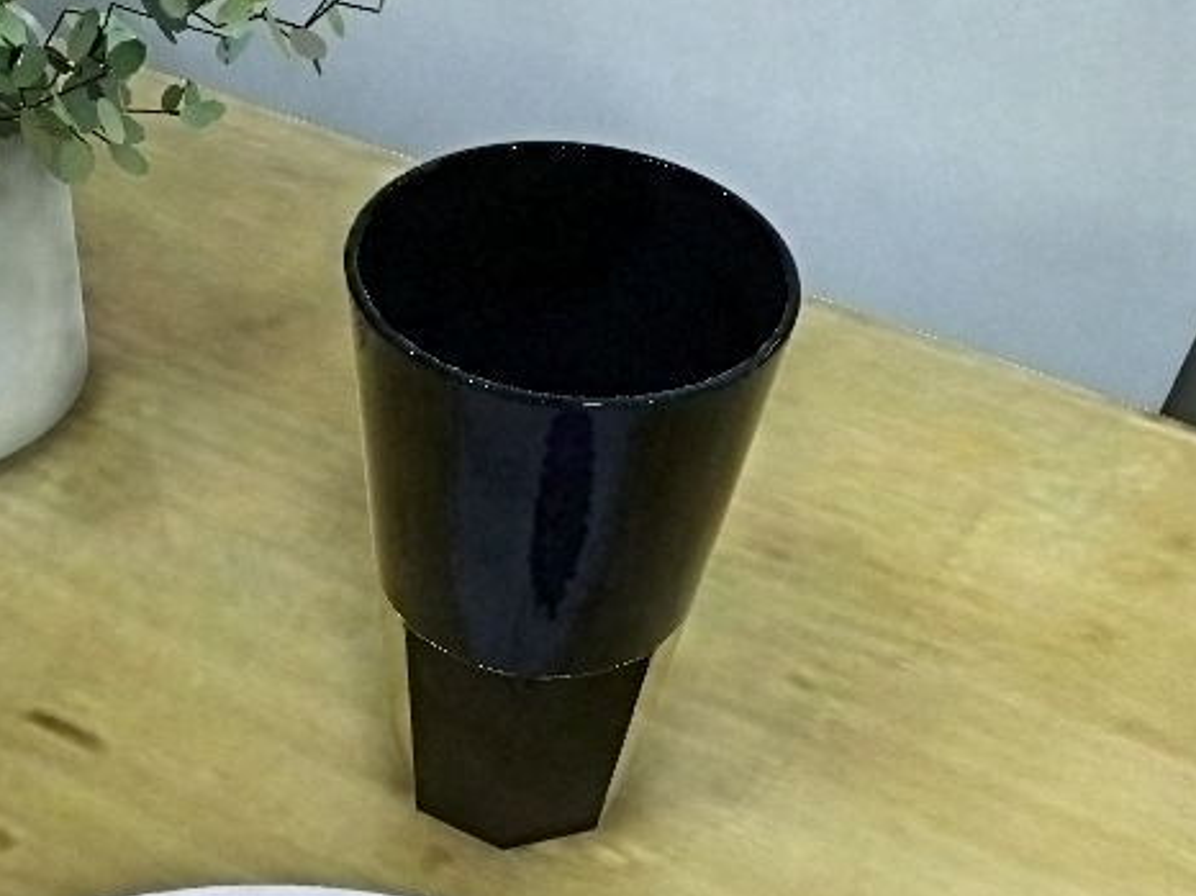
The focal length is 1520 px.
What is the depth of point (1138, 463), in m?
0.42
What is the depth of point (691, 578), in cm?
26.9
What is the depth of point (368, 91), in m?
0.56
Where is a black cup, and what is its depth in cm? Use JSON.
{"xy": [617, 458], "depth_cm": 22.9}
